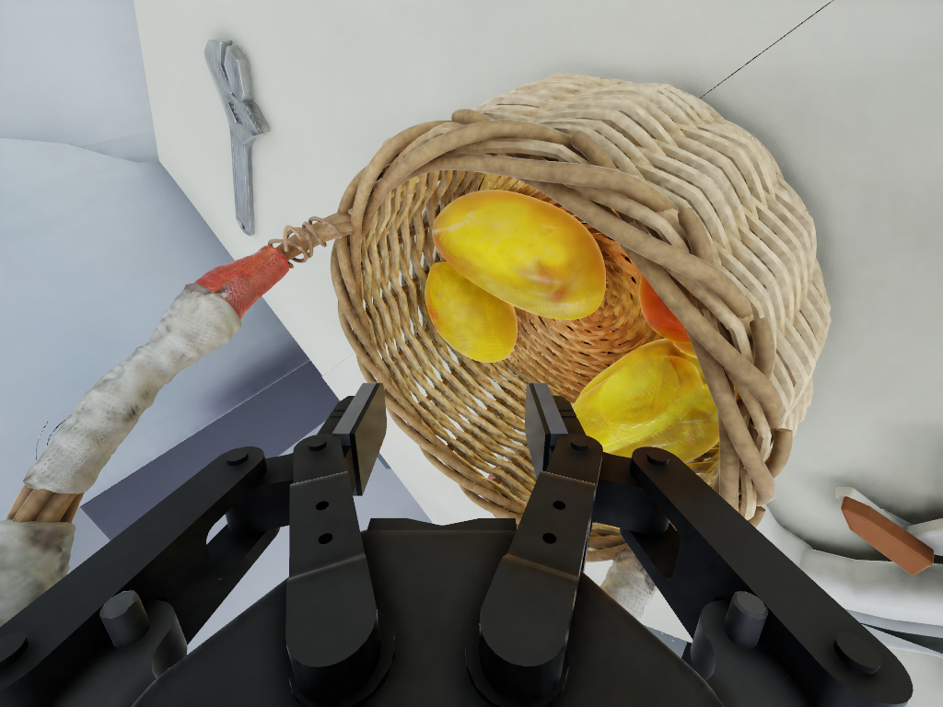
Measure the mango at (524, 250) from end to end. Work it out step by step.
True size ≈ 9.5 cm
Endpoints: (442, 209), (604, 291)
Size in the image = √((604 − 442)² + (291 − 209)²) = 182 px
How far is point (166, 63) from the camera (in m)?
0.429
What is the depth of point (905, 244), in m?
0.142
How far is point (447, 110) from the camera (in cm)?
23.4
